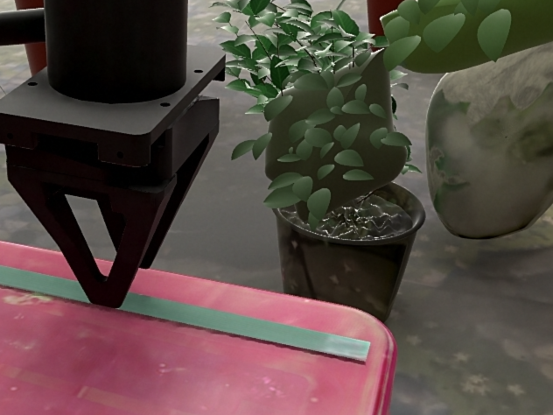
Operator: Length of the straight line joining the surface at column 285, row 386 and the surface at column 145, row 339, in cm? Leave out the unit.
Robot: 6.8
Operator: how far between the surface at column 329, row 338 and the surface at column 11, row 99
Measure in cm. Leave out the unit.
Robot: 17.4
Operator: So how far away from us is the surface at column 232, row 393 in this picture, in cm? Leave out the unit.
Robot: 40.2
